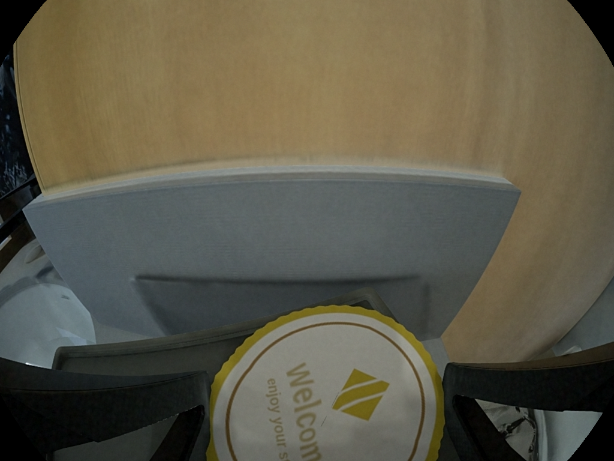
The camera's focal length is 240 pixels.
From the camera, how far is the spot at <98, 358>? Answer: The camera is 3.2 inches from the spot at <98, 358>.
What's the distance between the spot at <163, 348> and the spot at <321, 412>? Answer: Close to 3.3 inches.
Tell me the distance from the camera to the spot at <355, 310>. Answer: I'd estimate 3.4 inches.
